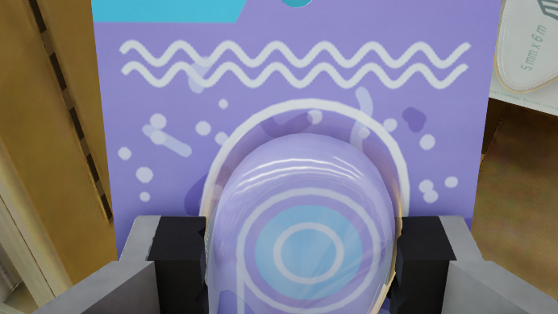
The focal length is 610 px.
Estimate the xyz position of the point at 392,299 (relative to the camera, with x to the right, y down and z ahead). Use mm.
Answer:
(22, 28, 119)

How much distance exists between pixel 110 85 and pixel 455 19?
2.61 inches

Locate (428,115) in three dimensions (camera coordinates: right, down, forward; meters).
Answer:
(0.029, -0.008, 0.120)

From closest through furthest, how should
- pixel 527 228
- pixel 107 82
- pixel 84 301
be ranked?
pixel 84 301 < pixel 107 82 < pixel 527 228

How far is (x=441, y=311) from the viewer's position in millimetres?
114

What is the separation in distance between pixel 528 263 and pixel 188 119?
29.6cm

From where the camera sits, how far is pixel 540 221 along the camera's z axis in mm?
377

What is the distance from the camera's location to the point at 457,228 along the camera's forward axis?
0.385 ft

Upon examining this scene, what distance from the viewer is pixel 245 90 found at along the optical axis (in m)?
0.118

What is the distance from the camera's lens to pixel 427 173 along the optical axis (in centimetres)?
12.5

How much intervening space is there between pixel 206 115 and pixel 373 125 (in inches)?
1.29

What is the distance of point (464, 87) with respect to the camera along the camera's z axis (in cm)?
11.8

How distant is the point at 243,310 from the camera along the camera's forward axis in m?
0.120

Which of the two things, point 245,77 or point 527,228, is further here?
point 527,228

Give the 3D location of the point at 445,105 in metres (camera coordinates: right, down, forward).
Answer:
(0.032, -0.010, 0.119)

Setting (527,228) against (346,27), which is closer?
(346,27)

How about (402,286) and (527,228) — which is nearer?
(402,286)

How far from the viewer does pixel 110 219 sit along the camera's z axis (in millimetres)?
359

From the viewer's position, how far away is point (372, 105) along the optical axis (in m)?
0.119

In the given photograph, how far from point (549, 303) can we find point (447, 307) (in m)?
0.019

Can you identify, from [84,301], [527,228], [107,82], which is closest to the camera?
[84,301]

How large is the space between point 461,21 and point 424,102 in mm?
16
